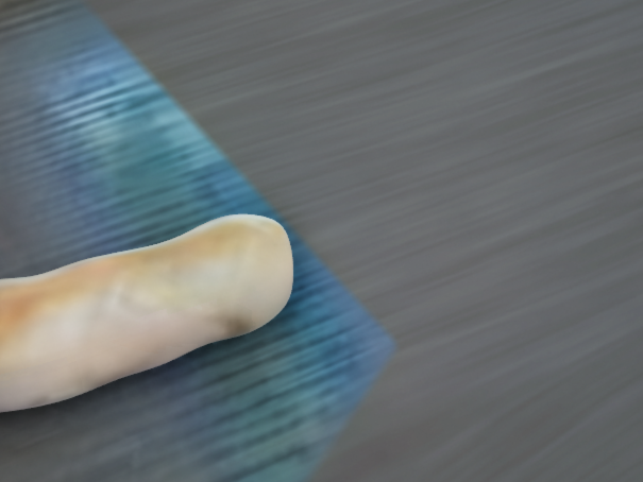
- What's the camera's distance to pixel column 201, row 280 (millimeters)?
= 307
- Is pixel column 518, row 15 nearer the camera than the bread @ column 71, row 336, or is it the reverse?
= bread @ column 71, row 336
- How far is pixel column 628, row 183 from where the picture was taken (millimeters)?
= 371
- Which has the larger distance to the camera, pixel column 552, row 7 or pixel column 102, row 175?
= pixel column 552, row 7
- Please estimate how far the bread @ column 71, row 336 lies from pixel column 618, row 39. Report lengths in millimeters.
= 214
